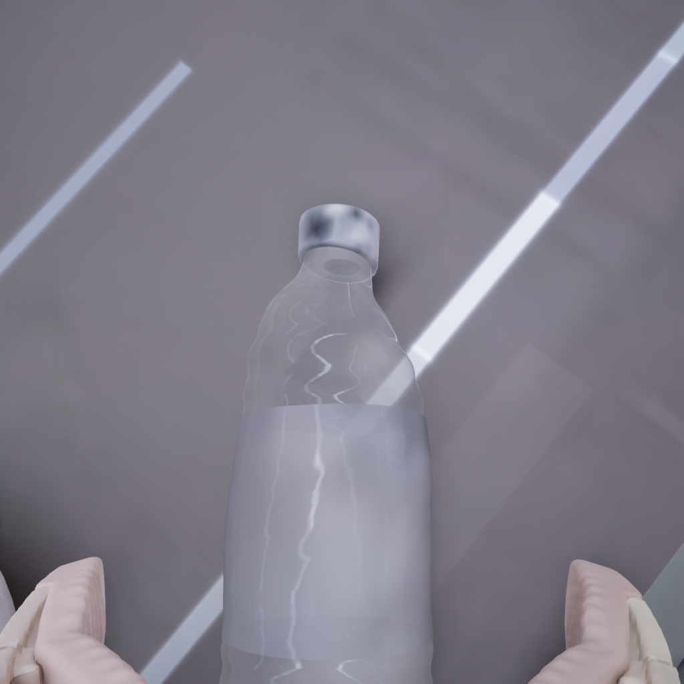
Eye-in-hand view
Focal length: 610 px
Laterally, the point at column 650, row 136 lies away from the gripper tips by 5 inches to the right.
Laterally, the point at column 629, row 284 lies away from the gripper tips by 4 inches to the right.
Laterally, the point at column 610, row 149 lies away from the gripper tips by 4 inches to the right.
The along-axis distance from the fingertips to the point at column 650, row 136 works out to 4 inches.
The forward offset of the point at column 610, row 149 from the gripper's fingertips along the tool axis is 4 inches.
